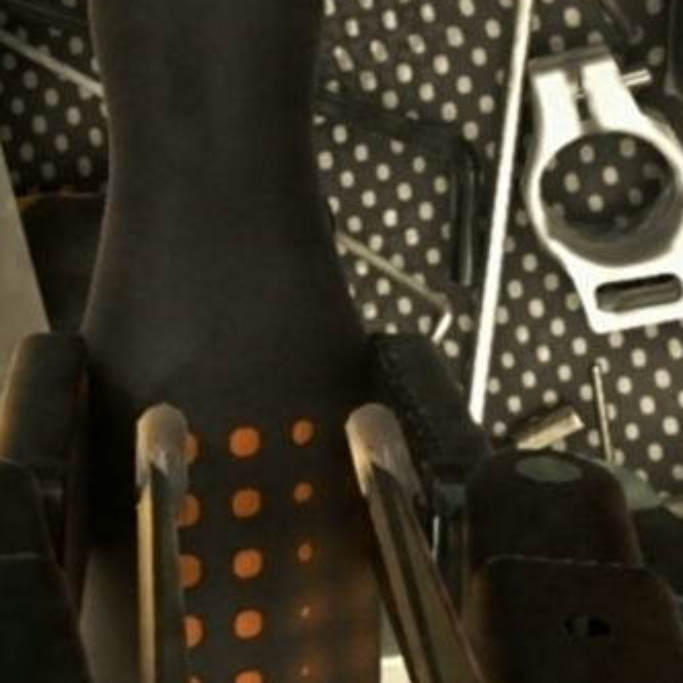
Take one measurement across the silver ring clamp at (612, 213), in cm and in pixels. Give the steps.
Real span: about 5.4 cm
Endpoints: (581, 47), (634, 326)
Span in the image = sqrt((634 - 581)^2 + (326 - 47)^2) = 284 px
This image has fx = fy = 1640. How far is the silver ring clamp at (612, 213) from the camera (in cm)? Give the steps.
Depth = focal length * real span / span in the image = 1640 * 5.4 / 284 = 31.2 cm
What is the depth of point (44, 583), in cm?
9.6
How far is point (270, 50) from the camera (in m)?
0.151
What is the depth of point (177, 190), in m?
0.153
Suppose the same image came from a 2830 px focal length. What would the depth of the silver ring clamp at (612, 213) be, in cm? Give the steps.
Depth = focal length * real span / span in the image = 2830 * 5.4 / 284 = 53.8 cm
